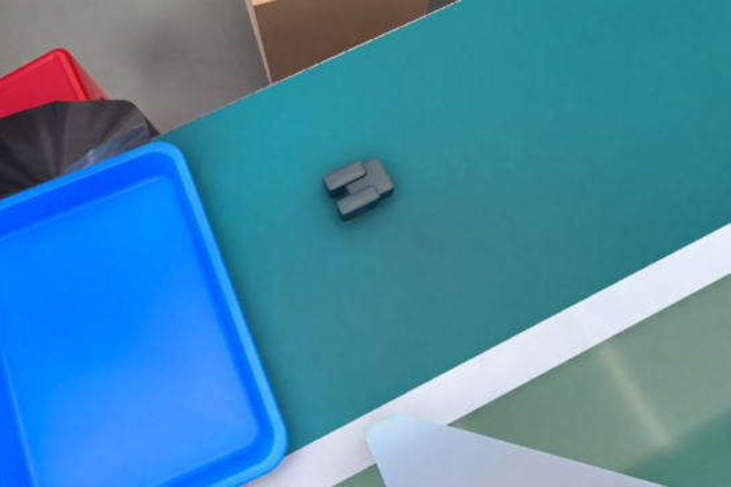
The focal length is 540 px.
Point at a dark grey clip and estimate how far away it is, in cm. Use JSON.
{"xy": [370, 186], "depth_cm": 53.2}
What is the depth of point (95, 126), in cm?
63.9
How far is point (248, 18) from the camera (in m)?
1.487
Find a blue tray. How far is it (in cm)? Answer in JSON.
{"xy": [53, 315], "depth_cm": 52.8}
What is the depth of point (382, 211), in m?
0.551
